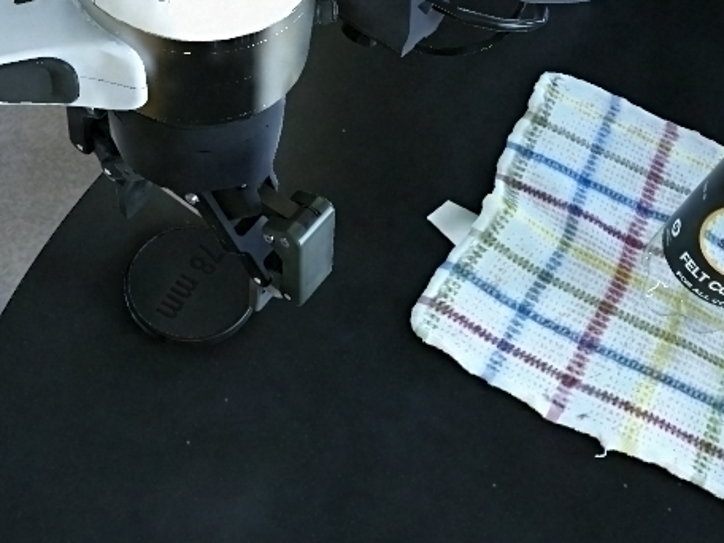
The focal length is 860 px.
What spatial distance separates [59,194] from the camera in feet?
4.555

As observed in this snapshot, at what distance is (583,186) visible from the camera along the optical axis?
0.589 metres

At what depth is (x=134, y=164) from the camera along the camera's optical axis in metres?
0.357

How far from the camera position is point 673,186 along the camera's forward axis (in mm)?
600

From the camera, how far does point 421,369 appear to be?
51.2 cm

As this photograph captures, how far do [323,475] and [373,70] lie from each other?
0.294 metres

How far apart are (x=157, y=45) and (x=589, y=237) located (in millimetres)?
366

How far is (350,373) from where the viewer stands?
504 mm

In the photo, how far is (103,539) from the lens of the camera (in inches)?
17.28

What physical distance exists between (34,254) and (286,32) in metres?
1.151

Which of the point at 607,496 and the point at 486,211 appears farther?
the point at 486,211

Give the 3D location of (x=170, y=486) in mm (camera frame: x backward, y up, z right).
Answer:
(-457, -117, -104)

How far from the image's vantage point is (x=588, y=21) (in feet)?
2.192

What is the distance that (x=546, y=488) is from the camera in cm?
49.0

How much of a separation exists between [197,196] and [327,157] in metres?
0.195

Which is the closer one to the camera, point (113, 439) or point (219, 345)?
point (113, 439)

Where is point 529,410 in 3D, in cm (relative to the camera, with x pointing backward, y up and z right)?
(-51.0, -8.2, 9.9)

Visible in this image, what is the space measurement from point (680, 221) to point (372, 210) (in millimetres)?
185

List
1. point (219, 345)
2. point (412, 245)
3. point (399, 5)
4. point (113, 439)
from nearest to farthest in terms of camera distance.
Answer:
point (399, 5)
point (113, 439)
point (219, 345)
point (412, 245)

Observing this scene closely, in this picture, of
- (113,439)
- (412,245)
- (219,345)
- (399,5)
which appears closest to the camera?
(399,5)

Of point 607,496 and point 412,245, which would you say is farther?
point 412,245

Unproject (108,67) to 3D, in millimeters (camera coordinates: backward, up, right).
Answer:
(-286, 68, -85)

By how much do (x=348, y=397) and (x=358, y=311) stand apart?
5.6 cm
